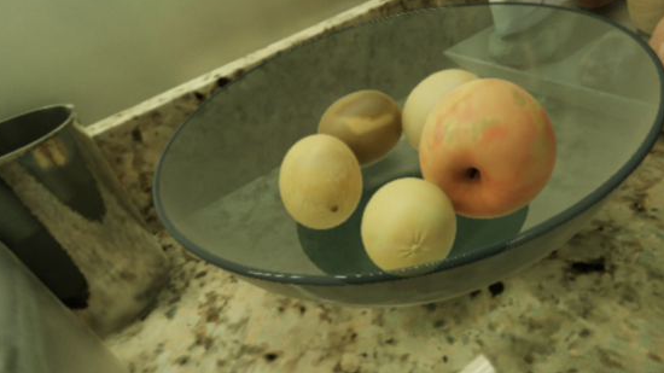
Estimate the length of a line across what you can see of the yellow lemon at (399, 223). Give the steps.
True span ≈ 5.4 cm
Endpoints: (361, 231), (455, 212)
Span in the image = √((455 - 361)² + (231 - 212)²) = 96 px
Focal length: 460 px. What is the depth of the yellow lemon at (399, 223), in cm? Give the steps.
Depth = focal length · true span / span in the image = 460 · 5.4 / 96 = 25.9 cm
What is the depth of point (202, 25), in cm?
37.4
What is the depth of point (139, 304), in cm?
32.6
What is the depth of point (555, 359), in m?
0.238
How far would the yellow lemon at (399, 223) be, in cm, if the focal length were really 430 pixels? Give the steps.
Depth = focal length · true span / span in the image = 430 · 5.4 / 96 = 24.2 cm
